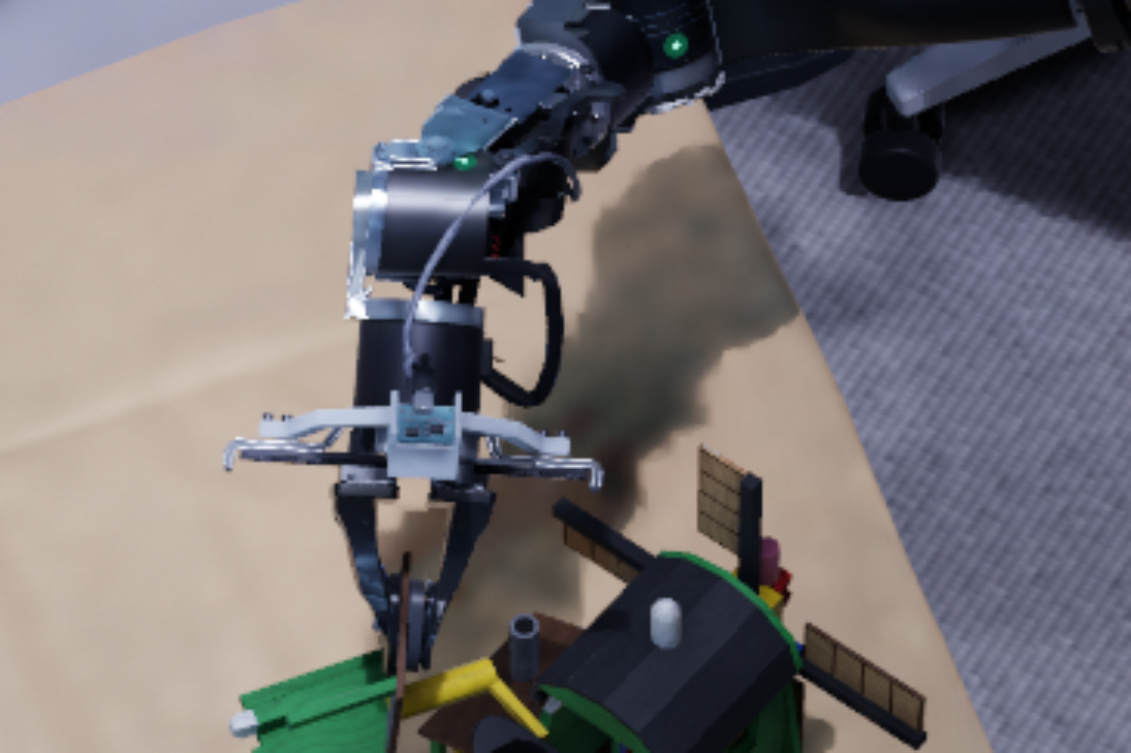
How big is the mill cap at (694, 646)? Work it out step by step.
Physical span ~ 9.8 cm
Opposite edges: (610, 736), (750, 588)
Span in pixels = sqrt((750 - 610)**2 + (736 - 588)**2) = 204 px
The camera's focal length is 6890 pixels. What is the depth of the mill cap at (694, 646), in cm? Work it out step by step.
Depth = focal length * physical span / span in pixels = 6890 * 9.8 / 204 = 331.0 cm
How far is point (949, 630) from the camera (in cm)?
436.1
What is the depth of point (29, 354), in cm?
360.0
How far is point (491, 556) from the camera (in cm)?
353.3
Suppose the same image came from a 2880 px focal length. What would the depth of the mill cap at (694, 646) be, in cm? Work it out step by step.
Depth = focal length * physical span / span in pixels = 2880 * 9.8 / 204 = 138.4 cm
